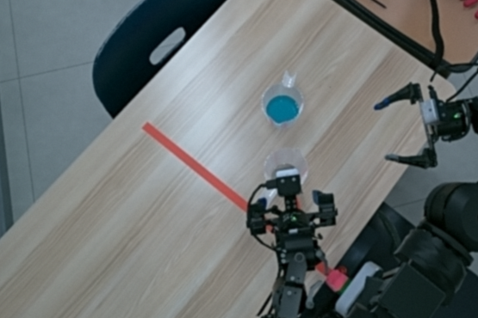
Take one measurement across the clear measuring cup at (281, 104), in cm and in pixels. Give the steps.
True size: about 9.7 cm
Endpoints: (267, 118), (298, 89)
Apparent size = sqrt((298 - 267)^2 + (118 - 89)^2) = 42 px
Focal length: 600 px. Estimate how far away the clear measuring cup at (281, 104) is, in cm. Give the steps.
Distance = focal length * true size / apparent size = 600 * 9.7 / 42 = 138.6 cm
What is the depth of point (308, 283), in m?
1.29
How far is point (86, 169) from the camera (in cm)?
134.6
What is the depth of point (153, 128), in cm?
138.8
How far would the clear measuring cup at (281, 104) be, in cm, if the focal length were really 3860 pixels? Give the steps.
Distance = focal length * true size / apparent size = 3860 * 9.7 / 42 = 891.5 cm
